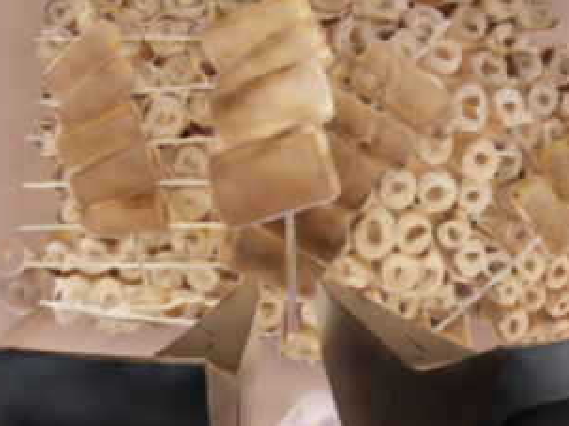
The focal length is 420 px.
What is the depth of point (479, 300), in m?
0.231
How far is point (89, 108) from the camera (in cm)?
16.4
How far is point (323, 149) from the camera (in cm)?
11.6
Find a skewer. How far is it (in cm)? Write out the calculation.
Location: (274, 159)
Edge pixels: (207, 165), (331, 158)
Size in pixels = √((331 - 207)² + (165 - 158)²) = 124 px
True size ≈ 3.7 cm
Distance from the camera = focal length × true size / size in pixels = 420 × 3.7 / 124 = 12.5 cm
